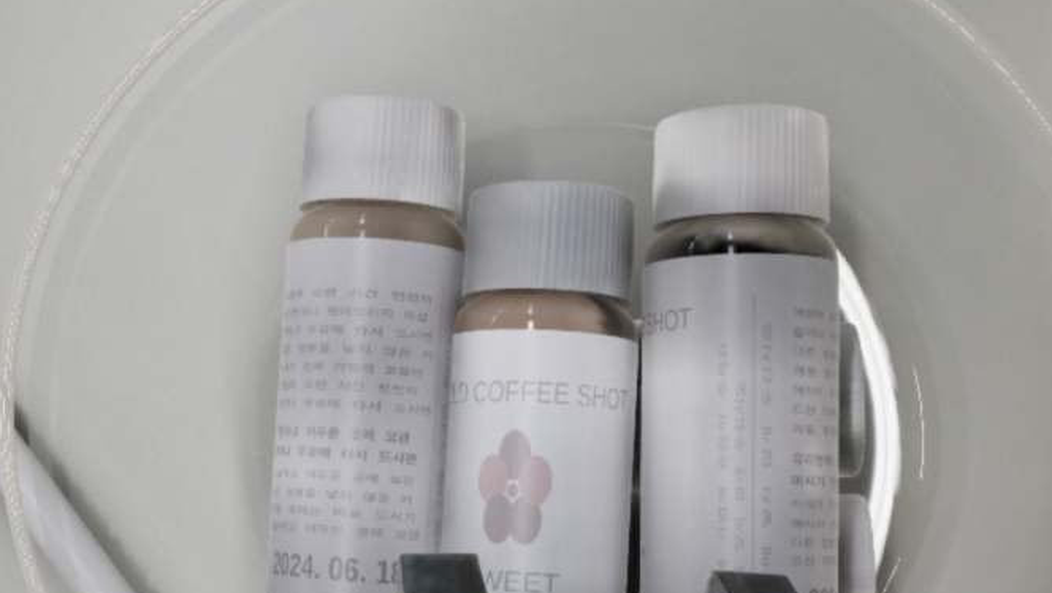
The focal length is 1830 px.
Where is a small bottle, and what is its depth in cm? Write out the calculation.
Pixel: (384, 186)
Endpoints: (277, 395), (448, 406)
Apparent size = sqrt((448 - 277)^2 + (406 - 395)^2) = 171 px
True size: about 2.2 cm
Distance = focal length * true size / apparent size = 1830 * 2.2 / 171 = 23.5 cm
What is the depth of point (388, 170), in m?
0.228
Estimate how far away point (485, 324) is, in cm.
22.6
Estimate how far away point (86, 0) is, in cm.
28.6
